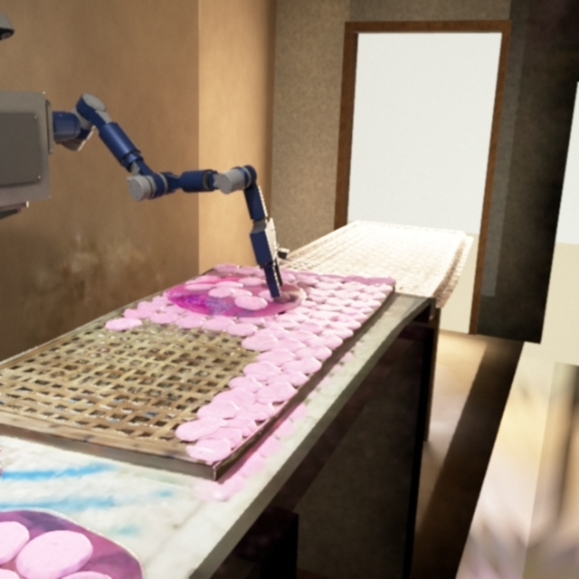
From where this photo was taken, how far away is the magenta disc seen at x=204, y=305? ~5.7 ft
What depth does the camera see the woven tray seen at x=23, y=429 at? ~3.6 ft
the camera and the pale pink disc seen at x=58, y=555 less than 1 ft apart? nope
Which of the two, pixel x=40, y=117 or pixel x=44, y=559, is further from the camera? pixel x=40, y=117
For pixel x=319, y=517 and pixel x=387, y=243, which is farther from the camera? pixel x=387, y=243
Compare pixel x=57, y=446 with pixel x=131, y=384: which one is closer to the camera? pixel x=57, y=446
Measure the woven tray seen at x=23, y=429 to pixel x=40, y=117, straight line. ~3.0 ft
